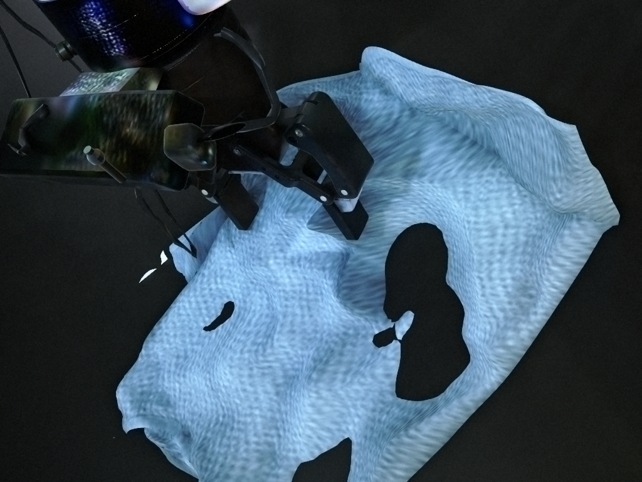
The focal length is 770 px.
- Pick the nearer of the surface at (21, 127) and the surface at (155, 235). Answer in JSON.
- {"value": "surface at (21, 127)"}
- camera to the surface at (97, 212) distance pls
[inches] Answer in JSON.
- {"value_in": 24.4}
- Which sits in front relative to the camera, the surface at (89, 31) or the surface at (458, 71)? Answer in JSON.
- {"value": "surface at (89, 31)"}
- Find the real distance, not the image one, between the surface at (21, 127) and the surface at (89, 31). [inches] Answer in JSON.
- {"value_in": 2.5}
